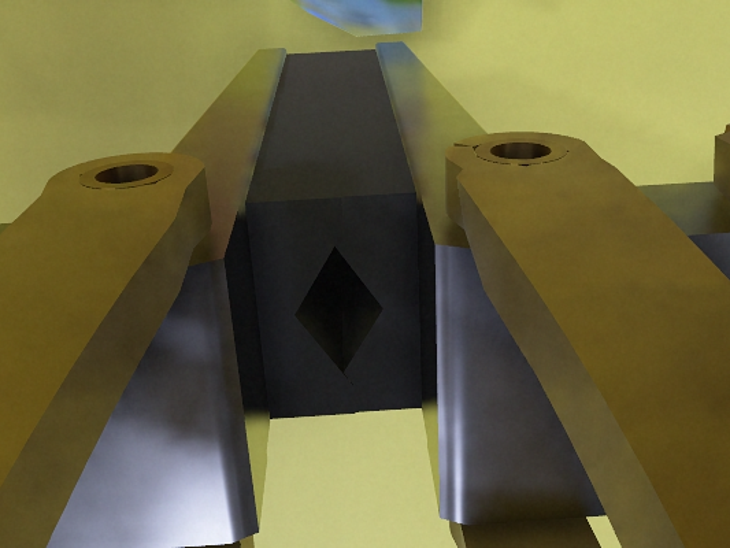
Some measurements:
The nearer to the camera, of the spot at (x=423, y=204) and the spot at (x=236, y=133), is the spot at (x=423, y=204).
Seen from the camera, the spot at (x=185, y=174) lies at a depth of 54mm.
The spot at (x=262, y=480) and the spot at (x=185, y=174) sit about 26mm from each other.
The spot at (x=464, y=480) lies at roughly 60mm from the camera.
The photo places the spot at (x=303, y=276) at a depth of 69mm.
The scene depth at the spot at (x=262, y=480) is 66mm.
